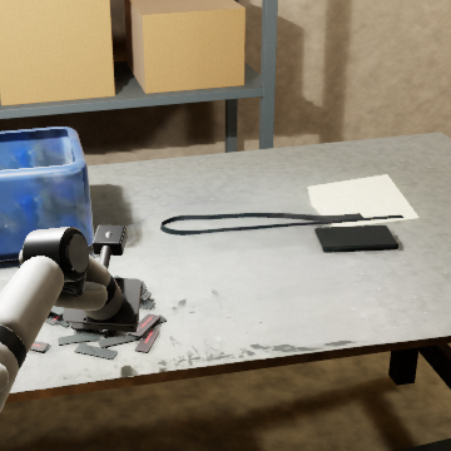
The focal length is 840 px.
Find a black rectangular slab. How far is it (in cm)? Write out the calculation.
Location: (326, 241)
Edges: (317, 240), (394, 237)
Apparent size = √((394 - 317)² + (240 - 237)²) = 77 px
True size ≈ 14.3 cm
Depth = focal length · true size / apparent size = 840 · 14.3 / 77 = 156.0 cm
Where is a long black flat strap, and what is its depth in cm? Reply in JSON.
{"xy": [345, 219], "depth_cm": 165.9}
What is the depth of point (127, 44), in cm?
266.5
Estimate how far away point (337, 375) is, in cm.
240.7
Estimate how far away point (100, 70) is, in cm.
235.8
